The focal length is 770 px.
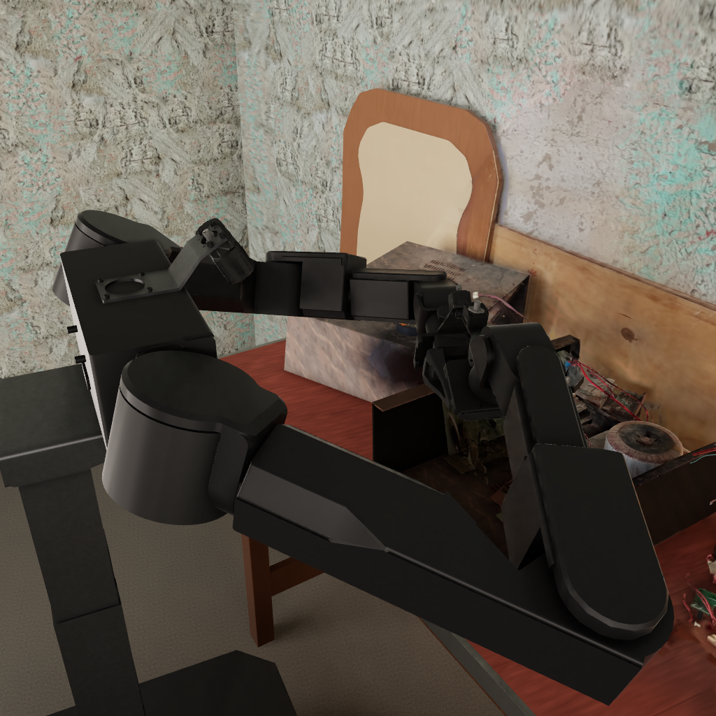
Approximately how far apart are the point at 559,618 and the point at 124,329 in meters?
0.451

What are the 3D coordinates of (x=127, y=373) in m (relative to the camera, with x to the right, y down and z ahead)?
(-0.187, 0.013, 0.623)

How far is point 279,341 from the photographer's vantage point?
1578 mm

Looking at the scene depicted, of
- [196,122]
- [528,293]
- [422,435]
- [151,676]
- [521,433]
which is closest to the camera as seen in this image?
[521,433]

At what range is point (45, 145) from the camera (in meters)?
2.170

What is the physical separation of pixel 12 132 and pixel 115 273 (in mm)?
1543

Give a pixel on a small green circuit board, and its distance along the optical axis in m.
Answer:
(703, 600), 0.949 m

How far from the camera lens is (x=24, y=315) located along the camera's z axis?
2.333 meters

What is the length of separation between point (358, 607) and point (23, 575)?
89.9 centimetres

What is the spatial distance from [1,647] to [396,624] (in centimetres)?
95.6

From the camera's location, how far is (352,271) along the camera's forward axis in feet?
3.990

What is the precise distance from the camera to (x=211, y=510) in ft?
2.110

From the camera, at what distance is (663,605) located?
54.6cm

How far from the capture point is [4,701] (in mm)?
1717

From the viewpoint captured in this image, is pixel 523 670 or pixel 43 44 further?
pixel 43 44

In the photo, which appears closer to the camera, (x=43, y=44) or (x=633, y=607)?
(x=633, y=607)

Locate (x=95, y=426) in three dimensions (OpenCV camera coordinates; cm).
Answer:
(-26.7, 7.0, 77.8)

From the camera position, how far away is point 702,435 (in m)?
1.373
